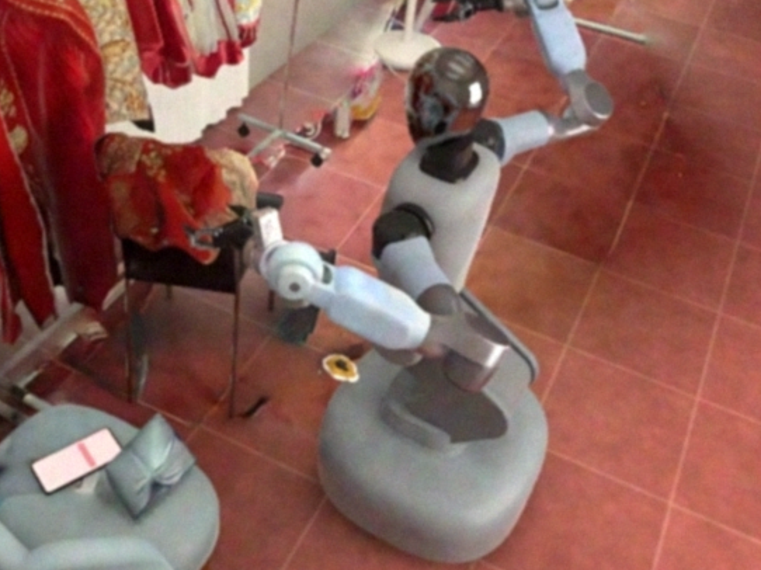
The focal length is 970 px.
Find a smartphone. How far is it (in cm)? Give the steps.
Pixel: (75, 461)
Endpoints: (37, 481), (117, 441)
Span in the image = √((117 − 37)² + (481 − 441)²) = 89 px
Real span ≈ 17.8 cm
Depth = focal length × real span / span in the image = 970 × 17.8 / 89 = 194.0 cm
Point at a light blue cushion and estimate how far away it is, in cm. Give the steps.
Pixel: (152, 461)
Endpoints: (118, 496), (179, 435)
Span in the image = √((179 − 118)² + (496 − 435)²) = 86 px
Real span ≈ 17.1 cm
Depth = focal length × real span / span in the image = 970 × 17.1 / 86 = 192.9 cm
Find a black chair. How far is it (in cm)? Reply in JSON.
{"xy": [139, 268], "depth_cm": 251.6}
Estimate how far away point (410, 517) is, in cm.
233.6
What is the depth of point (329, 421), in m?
2.500
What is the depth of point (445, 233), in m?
2.039
